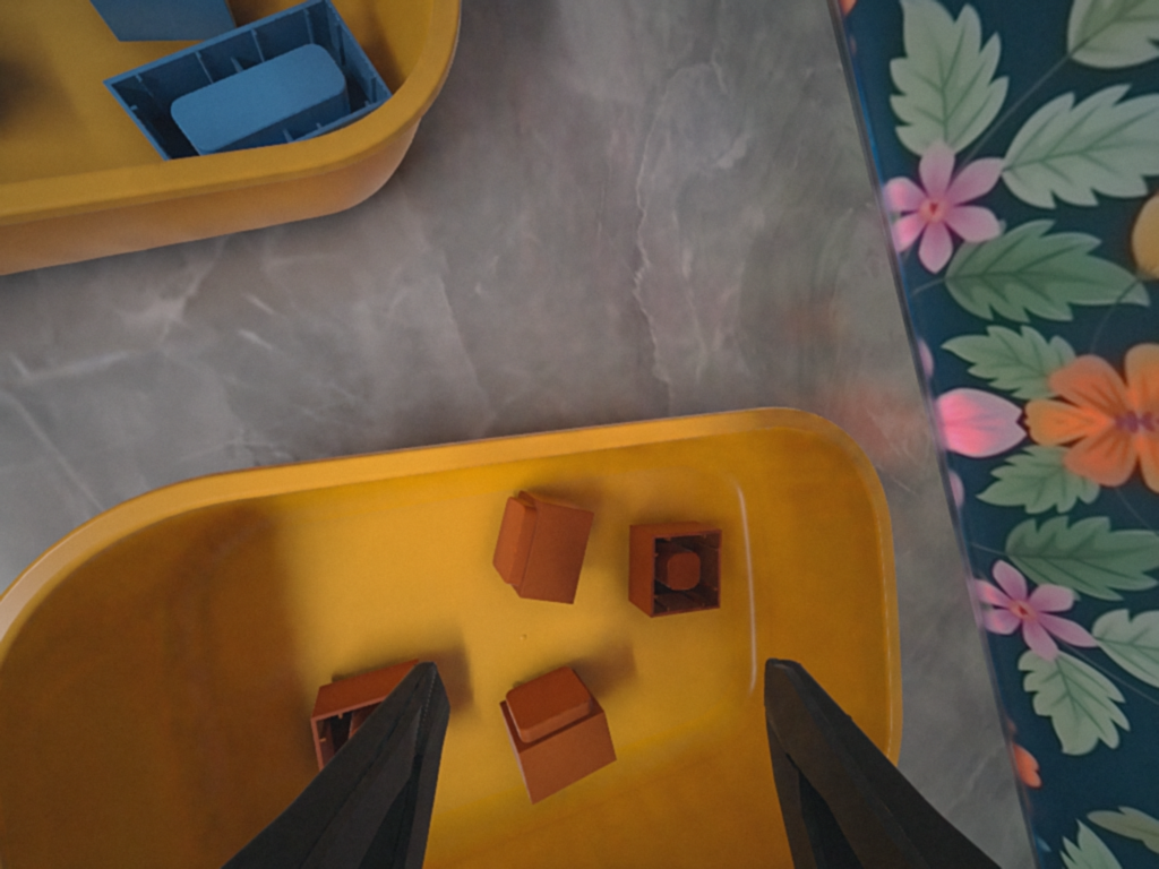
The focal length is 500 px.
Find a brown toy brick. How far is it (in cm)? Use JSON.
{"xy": [678, 565], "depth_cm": 19.4}
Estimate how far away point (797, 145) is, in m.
0.239
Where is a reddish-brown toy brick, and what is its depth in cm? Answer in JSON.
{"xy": [550, 715], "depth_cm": 17.0}
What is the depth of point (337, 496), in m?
0.168
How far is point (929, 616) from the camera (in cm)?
28.3
